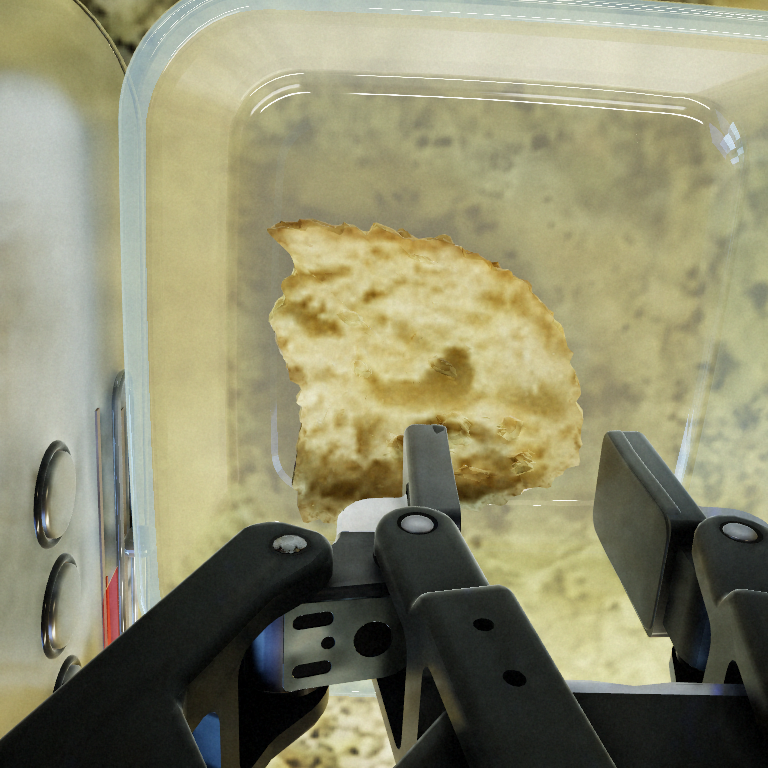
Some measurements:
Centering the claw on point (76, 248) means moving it 3 in to the left and 2 in up.
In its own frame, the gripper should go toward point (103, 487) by 4 in to the left and 1 in down.
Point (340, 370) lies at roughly 9 in from the camera.
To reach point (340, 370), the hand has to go left.
